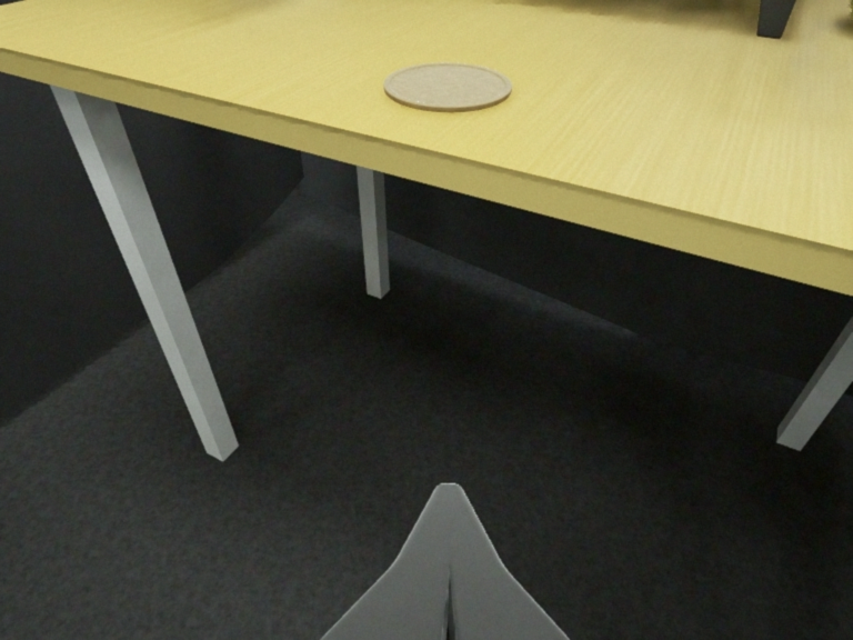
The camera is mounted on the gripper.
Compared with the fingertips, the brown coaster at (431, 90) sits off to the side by 16 millimeters left.
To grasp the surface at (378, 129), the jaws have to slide left.
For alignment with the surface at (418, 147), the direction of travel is left.
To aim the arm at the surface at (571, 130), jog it 73 millimeters right and 46 millimeters up.
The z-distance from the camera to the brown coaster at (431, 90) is 391 millimeters.
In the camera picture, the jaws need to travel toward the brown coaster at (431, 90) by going up.
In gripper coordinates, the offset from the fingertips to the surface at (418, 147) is 21 millimeters left, 38 millimeters up and 260 millimeters forward.
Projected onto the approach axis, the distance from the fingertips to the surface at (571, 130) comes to 283 millimeters.
